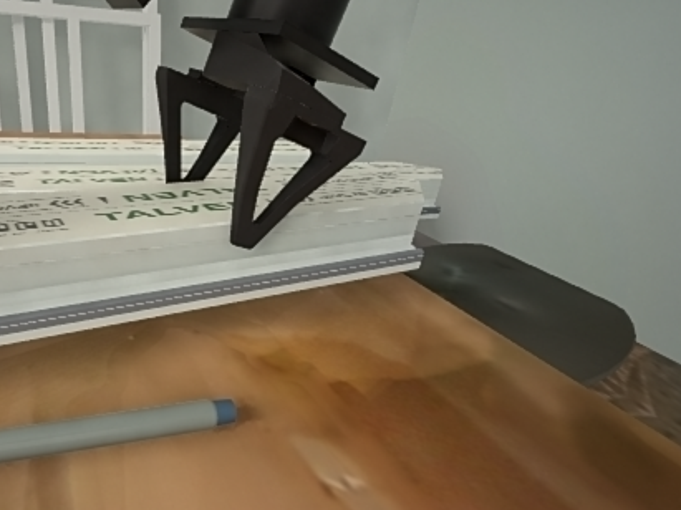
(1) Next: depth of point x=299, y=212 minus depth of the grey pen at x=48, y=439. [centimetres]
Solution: 13.8
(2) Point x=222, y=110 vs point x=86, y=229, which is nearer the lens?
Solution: point x=86, y=229
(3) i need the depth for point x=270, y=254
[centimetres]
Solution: 29.0
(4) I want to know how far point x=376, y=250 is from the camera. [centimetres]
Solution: 33.9
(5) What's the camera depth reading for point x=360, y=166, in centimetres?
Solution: 61.6
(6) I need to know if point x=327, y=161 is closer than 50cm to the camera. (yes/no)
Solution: yes
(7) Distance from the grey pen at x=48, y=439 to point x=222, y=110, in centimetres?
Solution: 23.3
